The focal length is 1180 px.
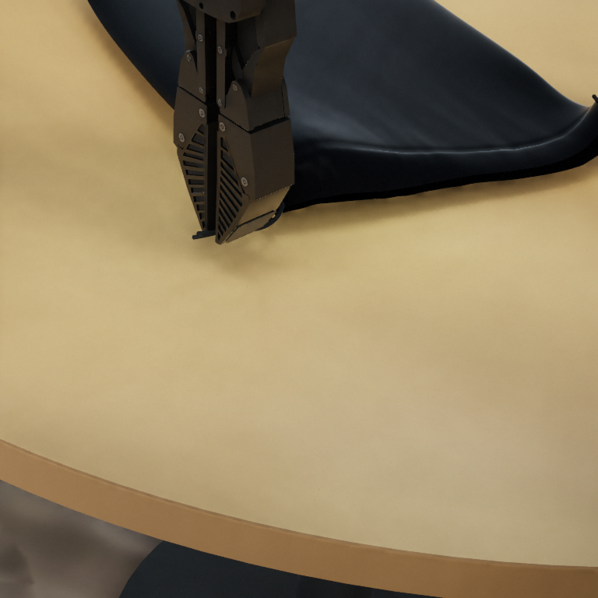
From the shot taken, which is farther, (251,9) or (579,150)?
(579,150)

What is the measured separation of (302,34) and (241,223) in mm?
254

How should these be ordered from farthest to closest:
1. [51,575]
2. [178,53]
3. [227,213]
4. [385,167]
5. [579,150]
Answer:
[51,575], [178,53], [579,150], [385,167], [227,213]

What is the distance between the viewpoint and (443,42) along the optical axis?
31.63 inches

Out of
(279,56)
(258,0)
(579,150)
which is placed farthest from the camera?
(579,150)

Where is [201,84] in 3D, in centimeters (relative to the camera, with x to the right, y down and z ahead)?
(-4.6, -10.1, 55.3)

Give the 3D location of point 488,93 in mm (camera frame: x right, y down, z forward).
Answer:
(122, -132, 754)

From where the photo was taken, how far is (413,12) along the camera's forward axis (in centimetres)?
83.9

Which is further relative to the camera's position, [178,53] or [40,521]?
[40,521]

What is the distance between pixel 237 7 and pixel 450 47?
1.130 ft

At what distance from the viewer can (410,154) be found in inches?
25.89

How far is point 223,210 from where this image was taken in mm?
581

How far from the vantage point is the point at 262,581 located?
1344 millimetres

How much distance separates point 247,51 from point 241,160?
5.3 centimetres

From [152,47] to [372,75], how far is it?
14.2 cm

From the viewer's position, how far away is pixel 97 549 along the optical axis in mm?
1391

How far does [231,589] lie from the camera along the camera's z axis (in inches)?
52.45

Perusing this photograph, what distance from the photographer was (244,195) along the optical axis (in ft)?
1.84

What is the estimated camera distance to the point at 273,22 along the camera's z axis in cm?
50.7

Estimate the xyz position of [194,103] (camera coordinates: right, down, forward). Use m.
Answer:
(-0.050, -0.094, 0.566)

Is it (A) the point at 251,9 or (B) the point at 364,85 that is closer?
(A) the point at 251,9

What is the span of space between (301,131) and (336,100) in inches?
3.00

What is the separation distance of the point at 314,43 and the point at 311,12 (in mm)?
55
